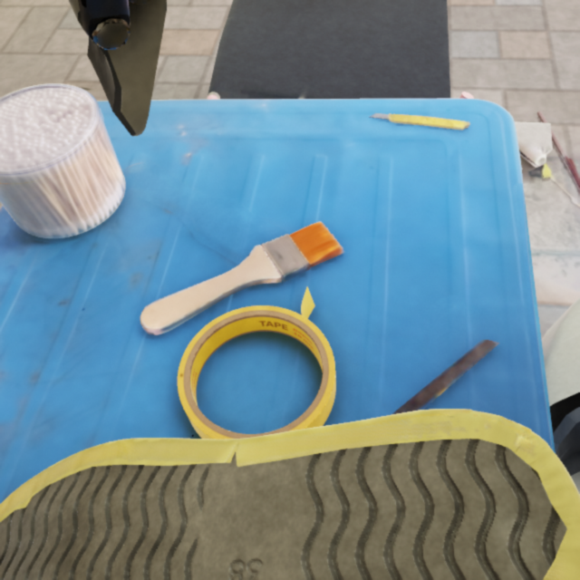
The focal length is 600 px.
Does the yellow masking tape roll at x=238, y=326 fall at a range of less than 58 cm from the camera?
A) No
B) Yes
B) Yes
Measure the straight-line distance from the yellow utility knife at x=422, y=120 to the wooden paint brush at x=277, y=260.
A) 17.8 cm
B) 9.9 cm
A) 17.8 cm
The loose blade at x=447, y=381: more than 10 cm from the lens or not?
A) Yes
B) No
A) Yes
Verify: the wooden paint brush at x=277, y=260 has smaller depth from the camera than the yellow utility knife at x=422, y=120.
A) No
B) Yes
B) Yes
